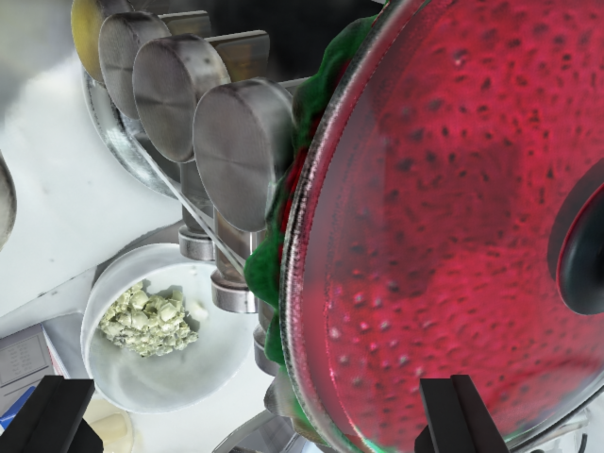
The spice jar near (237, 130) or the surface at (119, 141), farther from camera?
I think the surface at (119, 141).
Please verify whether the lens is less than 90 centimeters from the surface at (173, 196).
yes
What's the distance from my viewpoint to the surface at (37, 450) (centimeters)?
14.4 centimeters, roughly.
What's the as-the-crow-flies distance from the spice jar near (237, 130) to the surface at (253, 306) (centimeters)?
Around 18.2 centimeters, point to point.
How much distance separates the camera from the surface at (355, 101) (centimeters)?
The surface at (355, 101) sits about 18.4 centimeters away.
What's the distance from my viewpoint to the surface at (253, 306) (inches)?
14.7 inches, roughly.
